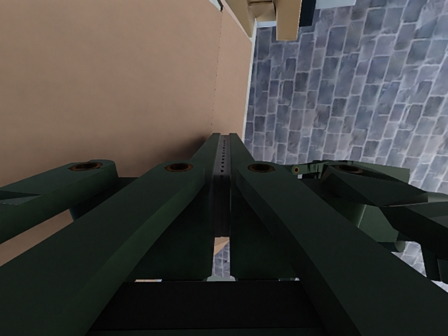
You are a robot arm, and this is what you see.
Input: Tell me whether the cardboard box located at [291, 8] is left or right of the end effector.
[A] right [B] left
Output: [A] right
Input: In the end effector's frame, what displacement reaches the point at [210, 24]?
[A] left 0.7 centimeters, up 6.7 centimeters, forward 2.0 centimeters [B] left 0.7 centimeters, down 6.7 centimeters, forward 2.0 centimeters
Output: [A] left 0.7 centimeters, up 6.7 centimeters, forward 2.0 centimeters
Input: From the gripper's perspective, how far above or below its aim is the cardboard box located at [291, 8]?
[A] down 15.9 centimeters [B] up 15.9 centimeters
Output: [B] up 15.9 centimeters
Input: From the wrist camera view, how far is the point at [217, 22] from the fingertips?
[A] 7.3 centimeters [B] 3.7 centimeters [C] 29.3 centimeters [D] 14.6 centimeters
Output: [A] 7.3 centimeters
